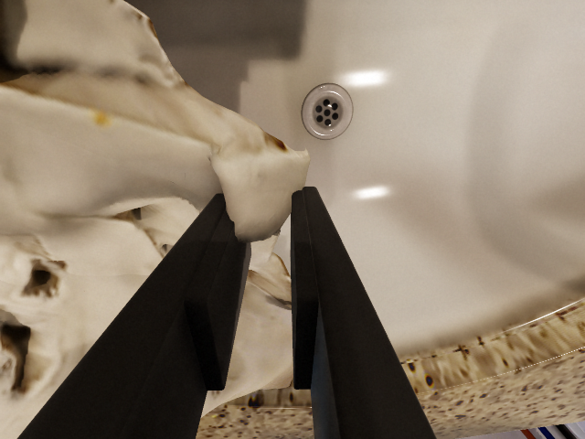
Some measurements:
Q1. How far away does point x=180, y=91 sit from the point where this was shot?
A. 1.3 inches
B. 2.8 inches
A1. B. 2.8 inches

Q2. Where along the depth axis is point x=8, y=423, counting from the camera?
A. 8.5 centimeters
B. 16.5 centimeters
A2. A. 8.5 centimeters

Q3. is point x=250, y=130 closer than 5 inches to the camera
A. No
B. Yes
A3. B. Yes

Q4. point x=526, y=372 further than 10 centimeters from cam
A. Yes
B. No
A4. A. Yes

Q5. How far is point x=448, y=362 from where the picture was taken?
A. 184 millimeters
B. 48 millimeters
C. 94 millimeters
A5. A. 184 millimeters

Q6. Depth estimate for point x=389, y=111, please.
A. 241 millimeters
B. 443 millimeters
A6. A. 241 millimeters

